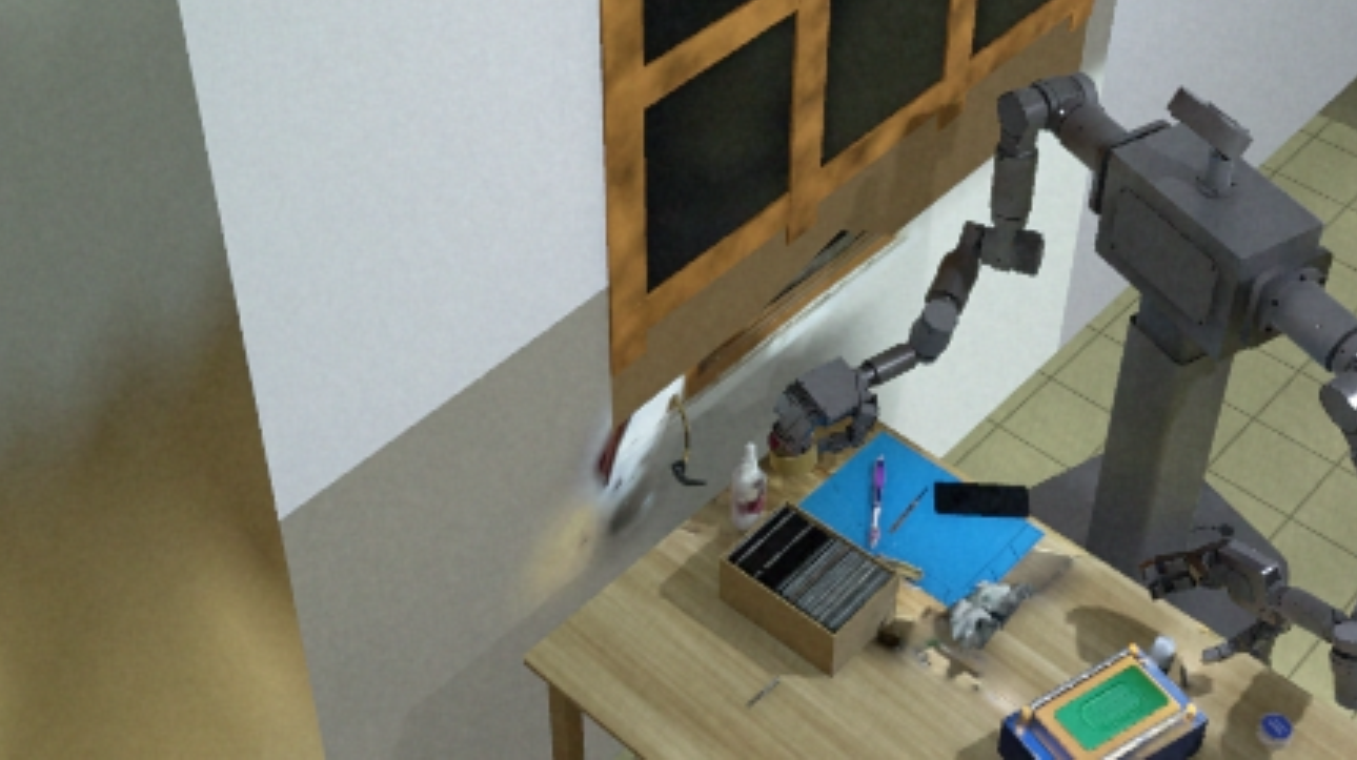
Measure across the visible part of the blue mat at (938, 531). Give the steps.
True size ≈ 34.0 cm
Edge pixels: (842, 466), (1002, 574)
Apparent size = √((1002 − 842)² + (574 − 466)²) = 193 px
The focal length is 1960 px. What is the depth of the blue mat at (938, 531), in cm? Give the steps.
Distance = focal length × true size ÷ apparent size = 1960 × 34.0 ÷ 193 = 345.3 cm
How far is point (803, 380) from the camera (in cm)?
335.9
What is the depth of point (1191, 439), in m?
3.46
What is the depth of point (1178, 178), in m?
3.19
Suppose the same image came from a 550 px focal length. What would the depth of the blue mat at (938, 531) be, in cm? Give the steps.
Distance = focal length × true size ÷ apparent size = 550 × 34.0 ÷ 193 = 96.9 cm
